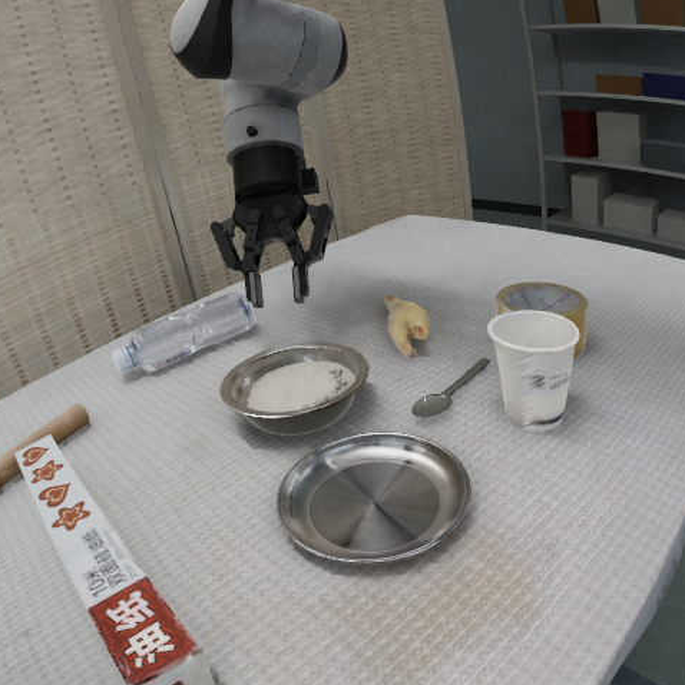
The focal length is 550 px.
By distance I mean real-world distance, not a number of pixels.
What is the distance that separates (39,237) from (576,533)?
81.6cm

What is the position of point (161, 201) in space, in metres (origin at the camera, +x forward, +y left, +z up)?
(0.935, 0.317, 0.265)

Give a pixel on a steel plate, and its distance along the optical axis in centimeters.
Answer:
(340,503), 39.0 centimeters

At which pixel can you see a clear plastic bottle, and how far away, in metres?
(212,317), 0.656 metres

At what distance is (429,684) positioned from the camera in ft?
0.82

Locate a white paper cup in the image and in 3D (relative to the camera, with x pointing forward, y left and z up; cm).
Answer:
(530, 356), at (40.6, -14.5, -0.6)

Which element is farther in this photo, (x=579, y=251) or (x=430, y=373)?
(x=579, y=251)

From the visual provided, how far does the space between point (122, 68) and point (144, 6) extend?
142 millimetres

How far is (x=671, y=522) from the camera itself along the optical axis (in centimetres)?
32.7

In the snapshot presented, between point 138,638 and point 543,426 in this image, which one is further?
point 543,426

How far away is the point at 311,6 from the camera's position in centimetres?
114.0

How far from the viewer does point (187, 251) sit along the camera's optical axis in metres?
1.00

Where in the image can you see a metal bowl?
(271,423)

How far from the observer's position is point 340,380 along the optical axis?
1.639ft

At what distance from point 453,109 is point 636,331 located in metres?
1.08

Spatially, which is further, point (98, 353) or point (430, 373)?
point (98, 353)

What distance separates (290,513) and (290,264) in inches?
24.65

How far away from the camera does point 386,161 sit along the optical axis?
54.28 inches

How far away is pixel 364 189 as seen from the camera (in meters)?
1.37

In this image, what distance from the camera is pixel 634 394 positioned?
1.544 feet

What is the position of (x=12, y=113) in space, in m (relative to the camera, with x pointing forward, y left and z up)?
(0.685, 0.478, 0.376)
